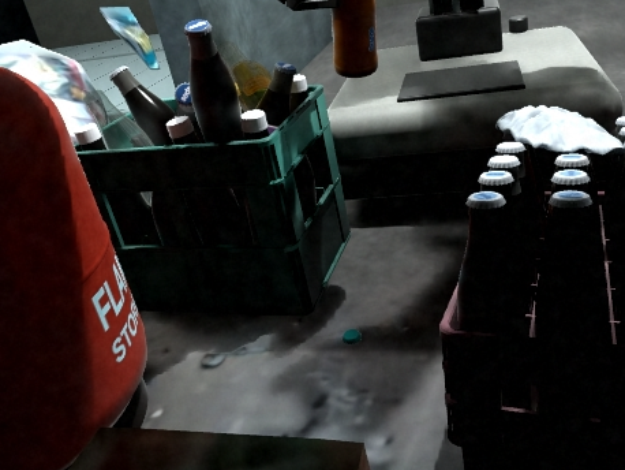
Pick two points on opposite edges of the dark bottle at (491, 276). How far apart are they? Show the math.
Actual size ≈ 11.1 cm
Endpoints: (491, 191), (491, 333)
Apparent size = 333 − 191 = 142 px
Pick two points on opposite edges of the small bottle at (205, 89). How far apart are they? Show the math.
Actual size ≈ 5.2 cm
Endpoints: (189, 93), (234, 84)
Apparent size = √((234 − 189)² + (93 − 84)²) = 46 px
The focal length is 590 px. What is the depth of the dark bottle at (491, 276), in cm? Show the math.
Depth = focal length × actual size ÷ apparent size = 590 × 11.1 ÷ 142 = 46.1 cm
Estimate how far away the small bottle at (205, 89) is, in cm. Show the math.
Depth = focal length × actual size ÷ apparent size = 590 × 5.2 ÷ 46 = 66.7 cm
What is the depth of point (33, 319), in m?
0.51
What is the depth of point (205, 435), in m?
0.34
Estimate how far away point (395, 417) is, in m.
0.62
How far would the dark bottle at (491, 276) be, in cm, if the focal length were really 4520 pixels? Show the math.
Depth = focal length × actual size ÷ apparent size = 4520 × 11.1 ÷ 142 = 353.3 cm
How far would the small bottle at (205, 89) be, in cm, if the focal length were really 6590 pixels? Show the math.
Depth = focal length × actual size ÷ apparent size = 6590 × 5.2 ÷ 46 = 745.0 cm
